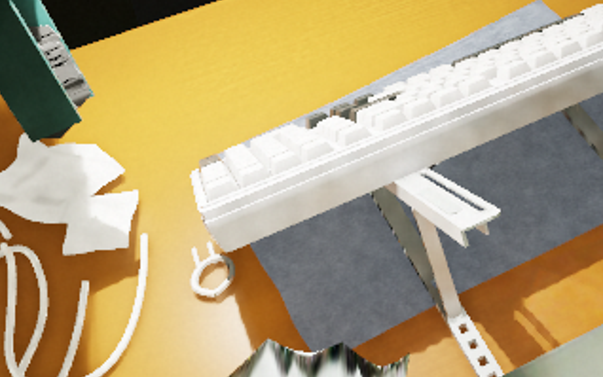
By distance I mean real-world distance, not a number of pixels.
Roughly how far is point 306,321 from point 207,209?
120 millimetres

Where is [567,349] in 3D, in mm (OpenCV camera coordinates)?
(118, 72, 297)

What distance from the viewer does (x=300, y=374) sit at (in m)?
0.348

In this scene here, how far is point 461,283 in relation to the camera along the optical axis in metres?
0.471

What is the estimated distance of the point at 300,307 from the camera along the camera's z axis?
0.482 metres

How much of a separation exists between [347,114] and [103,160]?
0.648 feet

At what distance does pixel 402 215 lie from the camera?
505 mm

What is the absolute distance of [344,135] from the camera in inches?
16.43

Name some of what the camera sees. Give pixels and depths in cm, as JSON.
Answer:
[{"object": "white keyboard", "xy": [552, 69], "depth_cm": 42.1}, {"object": "crumpled white tissue", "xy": [35, 171], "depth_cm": 58.2}, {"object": "silver folding laptop stand", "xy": [575, 116], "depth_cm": 53.1}]

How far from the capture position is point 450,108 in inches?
16.38

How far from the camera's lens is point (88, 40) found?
1.837 m

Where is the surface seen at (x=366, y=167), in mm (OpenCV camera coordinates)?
(39, -12, 409)

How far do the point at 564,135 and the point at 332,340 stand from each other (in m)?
0.241

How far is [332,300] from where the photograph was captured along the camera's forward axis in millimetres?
481
